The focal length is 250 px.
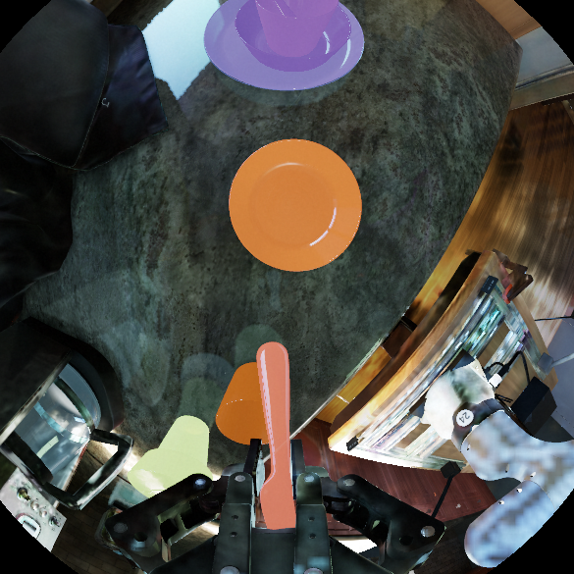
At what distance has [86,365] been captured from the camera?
0.891 feet

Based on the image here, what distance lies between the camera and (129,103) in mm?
199

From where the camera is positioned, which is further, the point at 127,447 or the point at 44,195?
the point at 127,447

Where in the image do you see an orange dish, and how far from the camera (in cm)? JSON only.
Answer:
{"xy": [313, 191], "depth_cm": 24.6}

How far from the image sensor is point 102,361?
0.953ft

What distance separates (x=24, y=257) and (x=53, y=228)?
95 mm

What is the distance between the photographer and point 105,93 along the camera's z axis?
186 mm

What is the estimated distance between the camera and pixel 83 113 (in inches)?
6.14

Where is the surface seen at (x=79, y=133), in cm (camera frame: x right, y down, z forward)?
(-22.7, -16.5, 16.6)

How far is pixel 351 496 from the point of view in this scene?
8.2 cm

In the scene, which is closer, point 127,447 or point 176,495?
point 176,495

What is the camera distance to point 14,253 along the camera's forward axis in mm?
209

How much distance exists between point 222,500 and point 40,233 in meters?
0.38

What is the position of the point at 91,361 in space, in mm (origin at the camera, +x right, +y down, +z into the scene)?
(-285, 113, 274)

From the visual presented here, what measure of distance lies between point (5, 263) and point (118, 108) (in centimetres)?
28.1

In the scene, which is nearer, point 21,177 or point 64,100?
point 64,100

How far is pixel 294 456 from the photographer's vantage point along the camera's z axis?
0.389 ft

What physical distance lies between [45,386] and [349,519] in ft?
1.14
